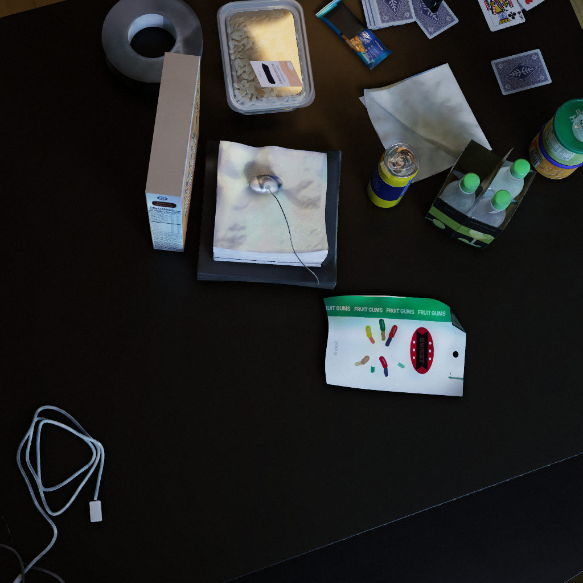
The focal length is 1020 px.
The estimated depth of the cereal box at (179,162) from the camera is four feet.
The point at (220,425) has a depth from the camera of five feet.
The point at (24,152) sits five feet from the camera.
The range from the camera to the point at (48,352) is five feet.
As the crow flies, the cereal box at (179,162) to the point at (347,476) is two feet.
The distance from the camera to the point at (347,476) comes out to five feet.
